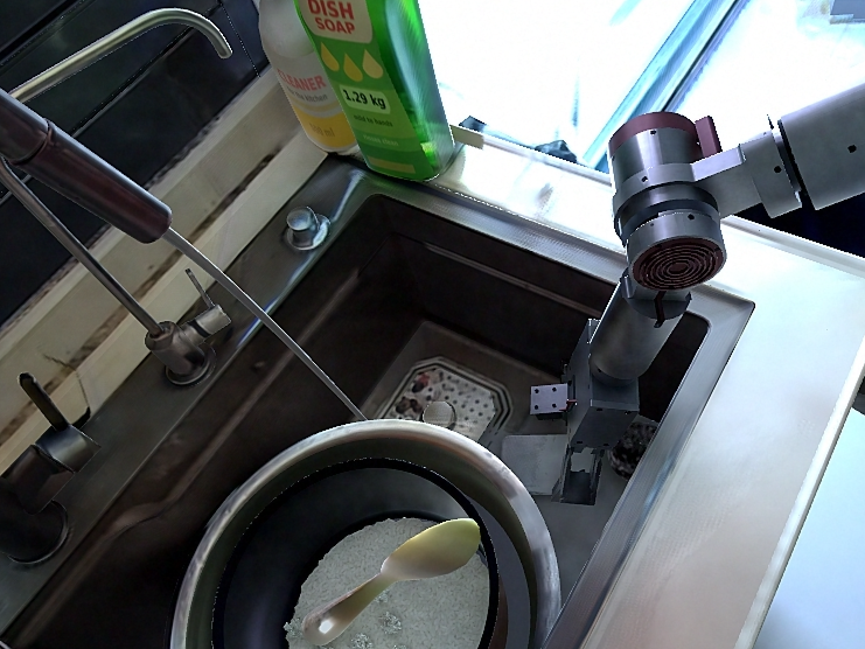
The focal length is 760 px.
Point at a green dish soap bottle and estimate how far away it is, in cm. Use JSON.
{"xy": [356, 25], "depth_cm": 59.3}
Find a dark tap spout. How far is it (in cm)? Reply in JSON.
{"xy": [106, 194], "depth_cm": 43.1}
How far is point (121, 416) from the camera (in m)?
0.65
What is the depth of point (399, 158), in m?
0.72
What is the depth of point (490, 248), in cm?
72.1
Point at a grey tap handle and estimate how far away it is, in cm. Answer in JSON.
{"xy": [75, 442], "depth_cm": 57.9}
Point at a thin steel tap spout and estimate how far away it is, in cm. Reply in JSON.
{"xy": [103, 47], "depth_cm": 47.7}
